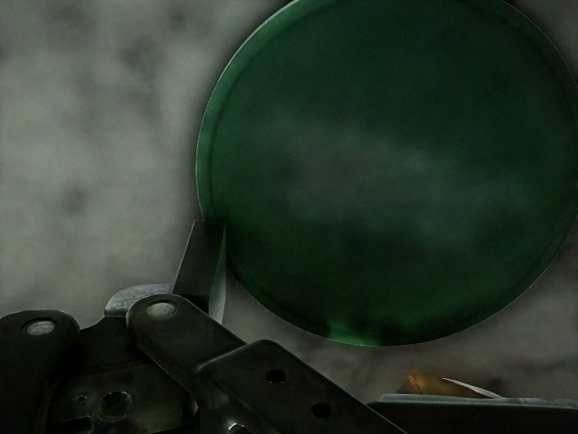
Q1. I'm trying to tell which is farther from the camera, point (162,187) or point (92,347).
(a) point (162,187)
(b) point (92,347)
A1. (a)

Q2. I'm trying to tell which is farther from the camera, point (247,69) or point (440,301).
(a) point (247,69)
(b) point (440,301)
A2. (b)

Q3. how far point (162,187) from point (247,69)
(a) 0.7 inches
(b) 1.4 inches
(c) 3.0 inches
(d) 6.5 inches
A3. (b)

